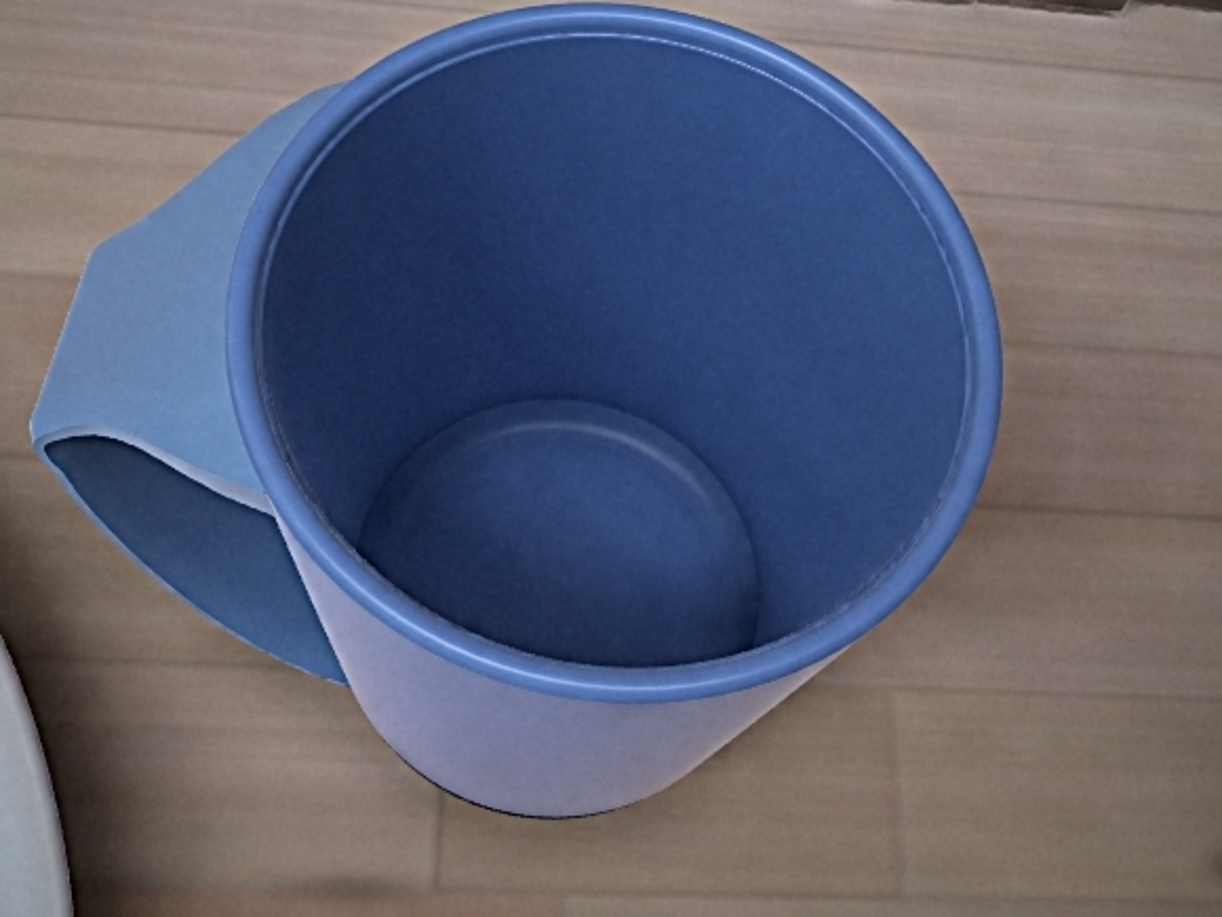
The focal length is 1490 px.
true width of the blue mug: 3 inches.
